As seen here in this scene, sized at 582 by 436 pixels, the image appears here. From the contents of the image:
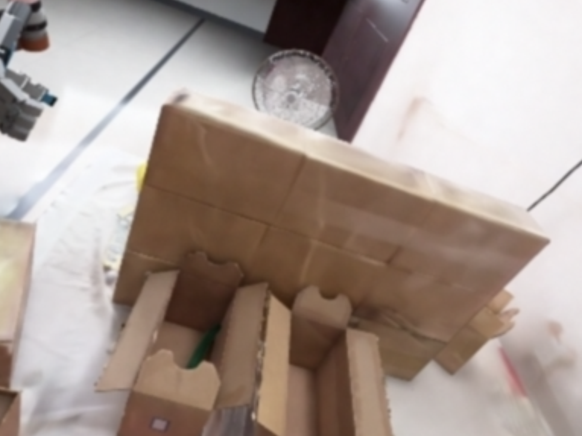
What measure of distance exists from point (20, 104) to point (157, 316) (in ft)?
1.504

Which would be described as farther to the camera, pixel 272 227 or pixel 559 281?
pixel 559 281

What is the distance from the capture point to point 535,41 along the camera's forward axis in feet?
3.976

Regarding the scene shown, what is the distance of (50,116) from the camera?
1.863 meters

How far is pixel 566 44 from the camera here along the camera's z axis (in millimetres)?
1095

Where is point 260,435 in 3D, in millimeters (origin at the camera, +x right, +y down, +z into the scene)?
(-50, 328, 672)

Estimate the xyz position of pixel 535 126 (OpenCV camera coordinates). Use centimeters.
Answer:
(70.6, -27.3, 114.2)

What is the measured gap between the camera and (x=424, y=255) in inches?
26.68

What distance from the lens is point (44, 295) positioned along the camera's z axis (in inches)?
28.68

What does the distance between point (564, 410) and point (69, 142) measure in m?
1.968

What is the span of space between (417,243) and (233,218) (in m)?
0.301

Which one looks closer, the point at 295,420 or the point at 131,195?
the point at 295,420

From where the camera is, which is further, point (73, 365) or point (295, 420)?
point (295, 420)

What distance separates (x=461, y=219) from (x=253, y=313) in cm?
36.0

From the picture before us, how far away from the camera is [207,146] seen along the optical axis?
0.562 metres

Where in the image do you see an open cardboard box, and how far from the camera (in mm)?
[184, 398], 552 mm

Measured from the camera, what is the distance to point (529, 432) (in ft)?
3.047

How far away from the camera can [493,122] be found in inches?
52.12
